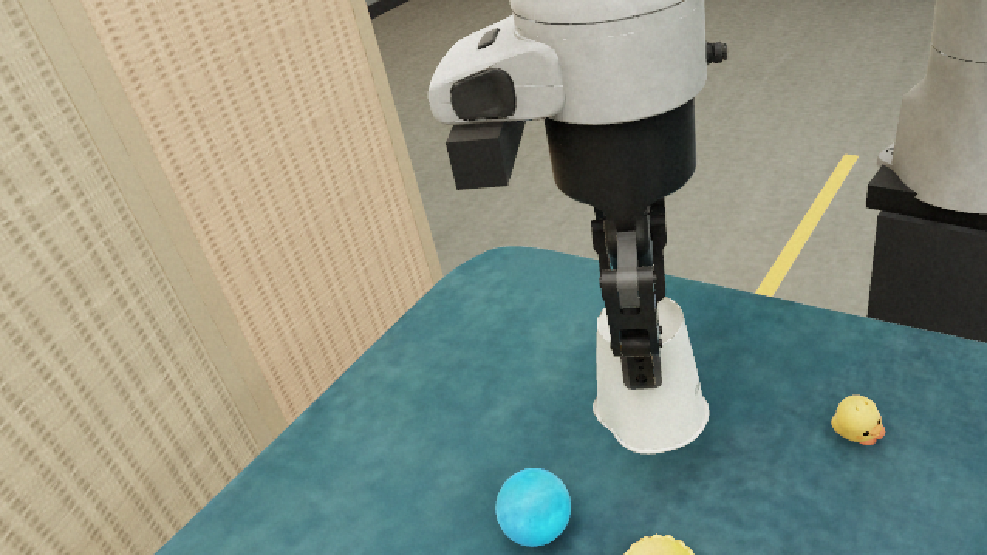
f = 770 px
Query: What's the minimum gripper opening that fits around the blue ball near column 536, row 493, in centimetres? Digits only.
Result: 4.8
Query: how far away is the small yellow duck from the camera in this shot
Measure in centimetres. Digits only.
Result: 53.8
